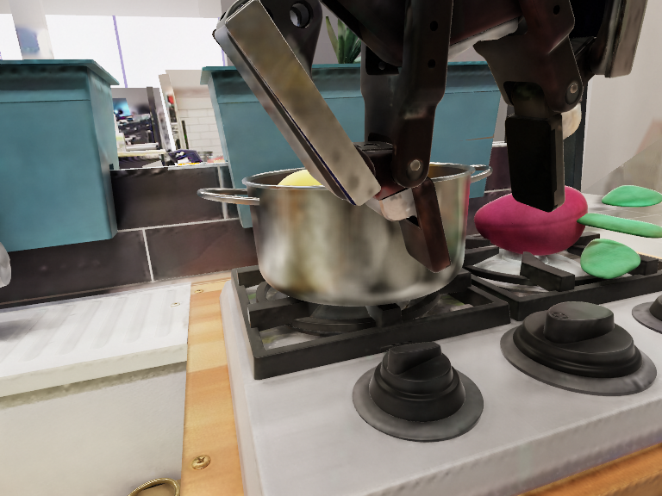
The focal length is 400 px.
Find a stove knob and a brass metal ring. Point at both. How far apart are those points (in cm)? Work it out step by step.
Stove knob: at (433, 391), depth ≈ 14.3 cm
Brass metal ring: at (177, 489), depth ≈ 24.8 cm
Difference in the image plane ≈ 16.5 cm
Depth difference = 24.8 − 14.3 = 10.5 cm
Total distance = √(difference in the image plane² + depth difference²) = √(16.5² + 10.5²) = 19.6 cm
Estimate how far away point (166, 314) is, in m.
0.286
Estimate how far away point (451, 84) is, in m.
0.336
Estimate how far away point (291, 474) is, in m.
0.125
